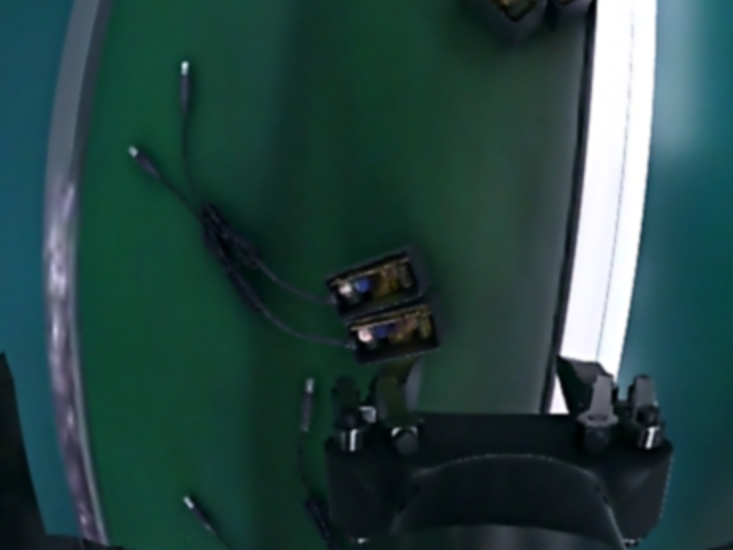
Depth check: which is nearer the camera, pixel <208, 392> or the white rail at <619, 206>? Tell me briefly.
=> The white rail at <619, 206>, I think.
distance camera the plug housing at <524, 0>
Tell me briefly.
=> I'd estimate 231 mm.
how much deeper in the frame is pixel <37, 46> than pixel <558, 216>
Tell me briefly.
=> Around 90 mm deeper.
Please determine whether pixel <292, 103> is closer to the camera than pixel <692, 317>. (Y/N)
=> N
